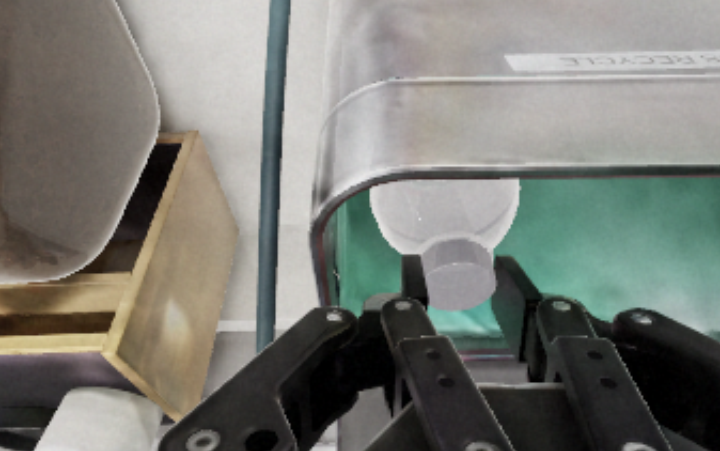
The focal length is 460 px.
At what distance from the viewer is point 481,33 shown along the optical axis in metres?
0.187

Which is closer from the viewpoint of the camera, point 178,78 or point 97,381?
point 97,381

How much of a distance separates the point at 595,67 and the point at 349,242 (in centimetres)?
14.8

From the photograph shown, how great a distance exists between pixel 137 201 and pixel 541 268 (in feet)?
1.143

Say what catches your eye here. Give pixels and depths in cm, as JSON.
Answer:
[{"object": "small white round container", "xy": [97, 428], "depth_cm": 26.5}]

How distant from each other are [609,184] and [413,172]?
0.240 m

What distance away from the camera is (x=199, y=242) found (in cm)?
36.8

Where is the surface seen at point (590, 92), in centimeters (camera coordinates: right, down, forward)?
(7.8, -4.4, 15.5)

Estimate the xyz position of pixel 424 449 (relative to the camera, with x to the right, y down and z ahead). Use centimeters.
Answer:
(1.1, 4.0, 7.8)

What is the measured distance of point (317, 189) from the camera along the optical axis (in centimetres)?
15.4

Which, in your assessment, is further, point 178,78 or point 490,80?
point 178,78

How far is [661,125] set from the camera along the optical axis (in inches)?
5.58

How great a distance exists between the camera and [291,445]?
0.256 ft

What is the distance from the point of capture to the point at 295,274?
43.2 centimetres

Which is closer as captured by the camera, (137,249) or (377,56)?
(377,56)

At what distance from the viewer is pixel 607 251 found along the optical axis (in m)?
0.276

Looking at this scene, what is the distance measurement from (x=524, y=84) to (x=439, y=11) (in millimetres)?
63

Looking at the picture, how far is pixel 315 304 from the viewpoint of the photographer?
407mm
